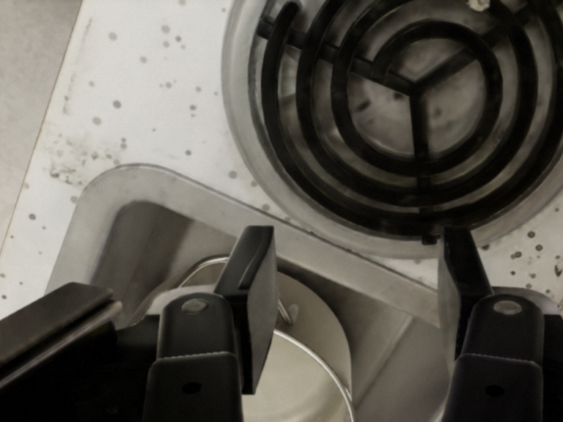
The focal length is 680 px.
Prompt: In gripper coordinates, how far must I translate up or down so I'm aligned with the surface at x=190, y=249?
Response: Go 2.9 inches down.

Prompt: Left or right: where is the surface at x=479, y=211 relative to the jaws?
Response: Right, judging by the image.

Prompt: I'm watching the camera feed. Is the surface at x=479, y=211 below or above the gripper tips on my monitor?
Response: In the picture, the surface at x=479, y=211 is above the gripper tips.

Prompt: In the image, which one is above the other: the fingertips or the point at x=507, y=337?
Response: In the image, the fingertips are above the point at x=507, y=337.

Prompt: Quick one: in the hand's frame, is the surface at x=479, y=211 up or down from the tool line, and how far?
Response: Shift 0.7 inches down.

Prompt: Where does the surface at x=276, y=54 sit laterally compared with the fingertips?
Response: About 1.1 inches left.

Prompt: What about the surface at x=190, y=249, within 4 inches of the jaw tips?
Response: no

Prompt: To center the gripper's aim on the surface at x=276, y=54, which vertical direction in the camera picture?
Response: Up.

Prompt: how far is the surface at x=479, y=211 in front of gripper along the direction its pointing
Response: 3.1 inches forward.

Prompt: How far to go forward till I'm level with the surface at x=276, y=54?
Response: Roughly 3.0 inches.

